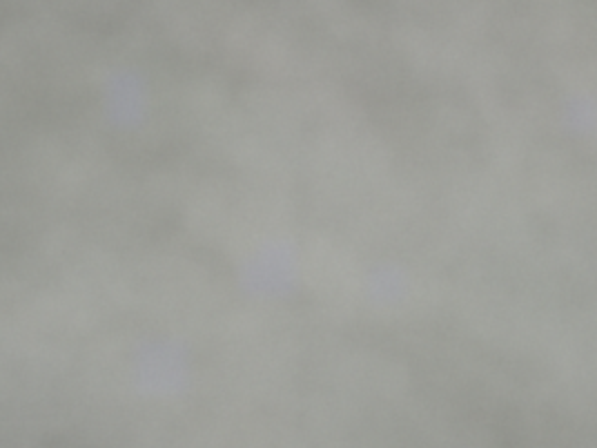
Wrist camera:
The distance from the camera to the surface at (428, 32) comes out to 31 cm.
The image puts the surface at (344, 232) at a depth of 20 cm.
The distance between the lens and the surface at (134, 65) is 22 cm.
